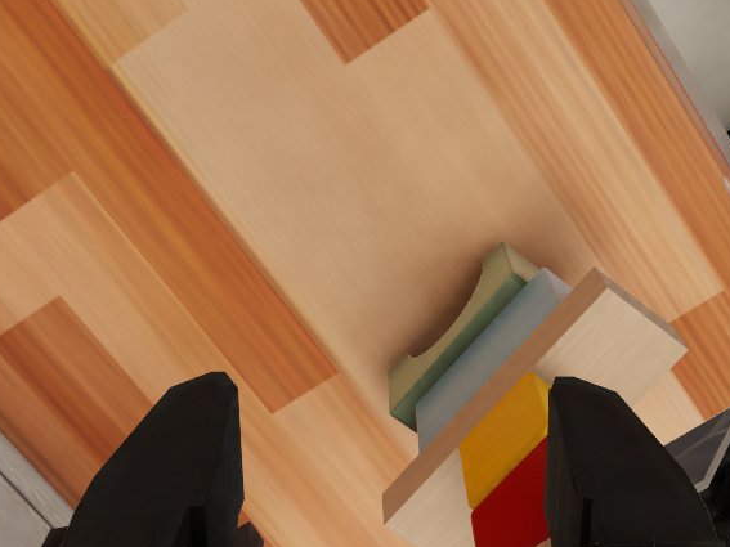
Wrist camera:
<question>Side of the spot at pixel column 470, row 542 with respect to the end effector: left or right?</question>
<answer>right</answer>
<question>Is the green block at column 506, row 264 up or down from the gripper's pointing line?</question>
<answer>down</answer>
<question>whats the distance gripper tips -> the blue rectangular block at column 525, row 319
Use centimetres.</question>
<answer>11.8</answer>
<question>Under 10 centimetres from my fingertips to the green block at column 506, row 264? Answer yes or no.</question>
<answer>no</answer>
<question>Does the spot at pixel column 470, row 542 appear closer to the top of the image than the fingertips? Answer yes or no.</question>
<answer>no</answer>
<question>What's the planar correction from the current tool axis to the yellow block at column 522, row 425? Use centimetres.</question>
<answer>3.1 right, then 3.7 down</answer>
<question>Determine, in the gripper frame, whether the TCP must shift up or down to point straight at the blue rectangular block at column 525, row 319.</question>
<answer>down</answer>
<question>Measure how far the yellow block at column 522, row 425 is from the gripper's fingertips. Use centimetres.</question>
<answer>8.0</answer>
